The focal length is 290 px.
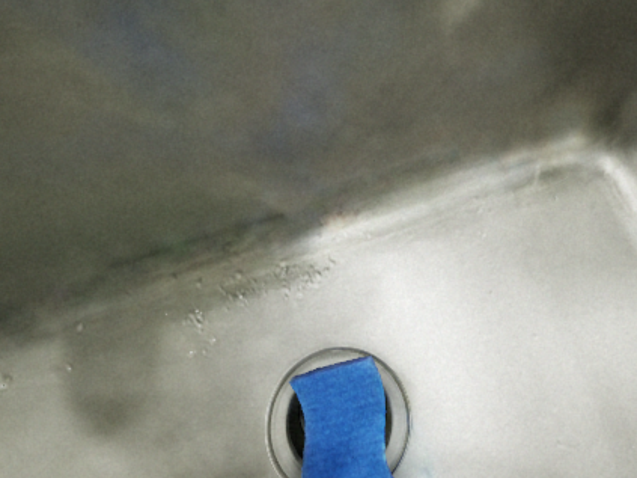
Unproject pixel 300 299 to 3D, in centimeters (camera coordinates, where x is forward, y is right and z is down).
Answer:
(25.8, -0.6, 5.7)

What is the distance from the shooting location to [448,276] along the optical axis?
0.237 metres

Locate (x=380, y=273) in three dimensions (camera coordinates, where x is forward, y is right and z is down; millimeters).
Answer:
(250, 64, 35)

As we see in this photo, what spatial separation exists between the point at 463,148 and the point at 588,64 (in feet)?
0.331

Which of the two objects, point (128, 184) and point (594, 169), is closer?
point (128, 184)

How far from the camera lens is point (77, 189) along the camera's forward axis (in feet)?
0.674

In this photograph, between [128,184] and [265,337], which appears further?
[265,337]

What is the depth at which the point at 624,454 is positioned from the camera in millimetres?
158

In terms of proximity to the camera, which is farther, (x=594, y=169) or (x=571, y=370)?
(x=594, y=169)

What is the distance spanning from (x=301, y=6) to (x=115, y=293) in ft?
0.839

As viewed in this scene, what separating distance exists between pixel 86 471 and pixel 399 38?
364 millimetres

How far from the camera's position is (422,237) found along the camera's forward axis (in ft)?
0.824

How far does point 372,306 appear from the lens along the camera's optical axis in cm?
24.5

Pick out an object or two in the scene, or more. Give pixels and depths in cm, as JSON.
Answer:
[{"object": "blue sponge cloth", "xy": [342, 409], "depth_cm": 20.9}]

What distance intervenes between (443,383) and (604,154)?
27.4 centimetres

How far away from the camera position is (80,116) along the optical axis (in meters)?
0.166

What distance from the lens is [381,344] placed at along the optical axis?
0.236 metres

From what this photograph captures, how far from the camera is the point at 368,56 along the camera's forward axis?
158mm
